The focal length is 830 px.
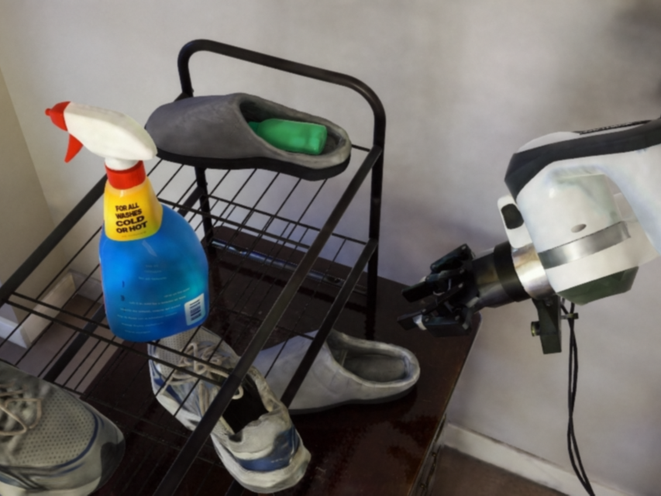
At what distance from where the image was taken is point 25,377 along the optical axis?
75.9 centimetres

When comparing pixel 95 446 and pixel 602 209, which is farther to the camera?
pixel 602 209

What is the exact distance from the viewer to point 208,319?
1287 mm

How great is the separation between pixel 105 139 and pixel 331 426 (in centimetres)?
60.0

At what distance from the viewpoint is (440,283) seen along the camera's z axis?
3.516 ft

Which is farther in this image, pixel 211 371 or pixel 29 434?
pixel 211 371

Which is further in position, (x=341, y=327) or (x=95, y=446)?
(x=341, y=327)

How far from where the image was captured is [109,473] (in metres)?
0.733

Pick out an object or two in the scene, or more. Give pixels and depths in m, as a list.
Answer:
- black shoe rack (199,193): 1.268 m

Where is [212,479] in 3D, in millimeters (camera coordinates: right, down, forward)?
(-156, 307, 1101)

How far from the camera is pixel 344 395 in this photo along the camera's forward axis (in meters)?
1.149

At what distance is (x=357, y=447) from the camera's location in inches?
44.53

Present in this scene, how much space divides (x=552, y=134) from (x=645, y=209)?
0.218 m

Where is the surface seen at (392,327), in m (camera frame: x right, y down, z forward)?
(0.096, 0.123, 1.273)

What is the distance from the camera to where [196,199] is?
1261 millimetres

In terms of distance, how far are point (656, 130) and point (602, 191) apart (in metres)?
0.168

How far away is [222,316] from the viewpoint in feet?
4.235

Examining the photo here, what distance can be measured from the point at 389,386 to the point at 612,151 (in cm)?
54.4
